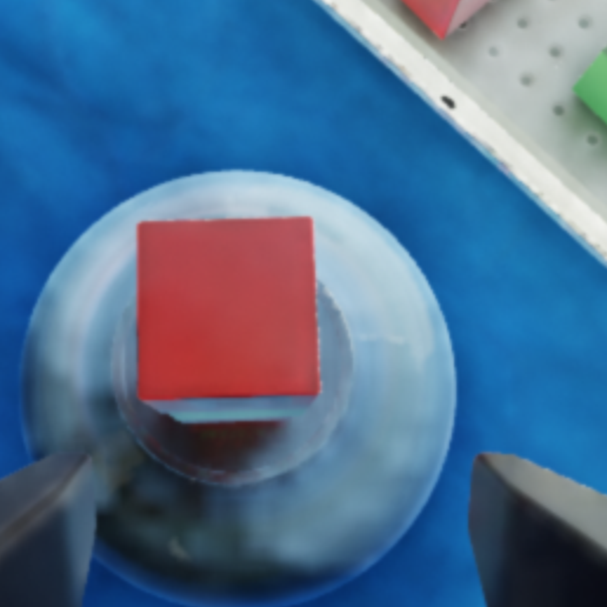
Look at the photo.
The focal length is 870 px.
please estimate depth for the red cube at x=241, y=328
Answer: 14.1 cm
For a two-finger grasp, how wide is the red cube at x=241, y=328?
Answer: 2.9 cm
